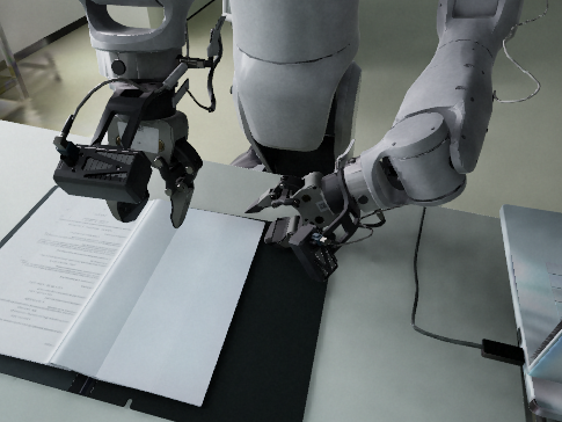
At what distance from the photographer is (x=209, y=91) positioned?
18.32 inches

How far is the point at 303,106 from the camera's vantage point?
0.77 m

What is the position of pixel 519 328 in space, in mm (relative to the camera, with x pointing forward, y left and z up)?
(420, -216, -107)

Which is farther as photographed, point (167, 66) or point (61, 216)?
point (61, 216)

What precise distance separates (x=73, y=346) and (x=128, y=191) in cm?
29.5

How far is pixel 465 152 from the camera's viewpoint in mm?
525

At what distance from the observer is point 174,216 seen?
451mm

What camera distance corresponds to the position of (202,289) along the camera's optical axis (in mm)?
593

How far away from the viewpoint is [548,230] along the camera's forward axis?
51.9 centimetres

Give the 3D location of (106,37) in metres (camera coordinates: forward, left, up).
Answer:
(0.356, 0.145, 0.143)

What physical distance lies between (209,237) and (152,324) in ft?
0.54

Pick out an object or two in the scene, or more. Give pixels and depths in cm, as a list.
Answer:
- black folder (116,324): 54.6 cm

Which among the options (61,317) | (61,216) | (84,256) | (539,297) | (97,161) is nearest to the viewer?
(97,161)

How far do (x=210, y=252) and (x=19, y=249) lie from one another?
0.939 feet

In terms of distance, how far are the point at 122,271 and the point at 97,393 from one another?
16.5 centimetres

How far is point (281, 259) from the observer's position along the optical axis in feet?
2.12

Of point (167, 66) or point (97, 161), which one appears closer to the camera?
point (97, 161)

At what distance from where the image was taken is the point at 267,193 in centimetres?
63.8
